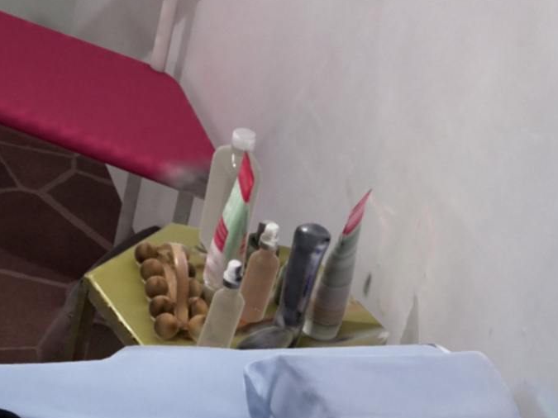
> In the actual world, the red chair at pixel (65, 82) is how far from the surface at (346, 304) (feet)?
About 3.1 ft apart.
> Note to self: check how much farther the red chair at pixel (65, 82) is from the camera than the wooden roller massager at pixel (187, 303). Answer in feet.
The red chair at pixel (65, 82) is farther by 2.6 ft.
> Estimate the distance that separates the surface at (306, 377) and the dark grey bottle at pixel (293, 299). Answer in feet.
I get 1.7 ft.
